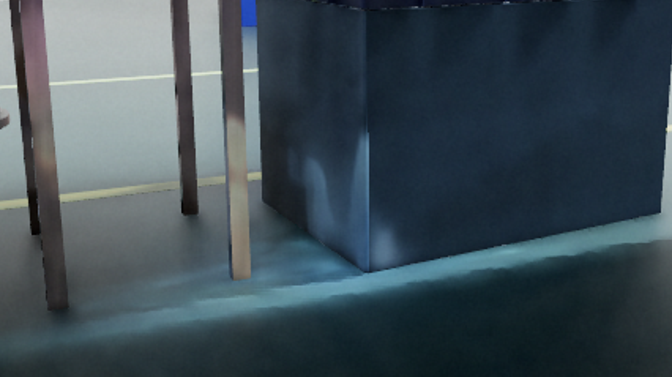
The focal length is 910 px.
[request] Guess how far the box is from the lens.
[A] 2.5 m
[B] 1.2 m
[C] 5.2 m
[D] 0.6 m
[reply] [B]
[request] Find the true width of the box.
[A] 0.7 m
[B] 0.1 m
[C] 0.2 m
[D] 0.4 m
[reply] [D]
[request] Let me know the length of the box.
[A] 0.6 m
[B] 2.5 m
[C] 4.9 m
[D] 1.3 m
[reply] [A]
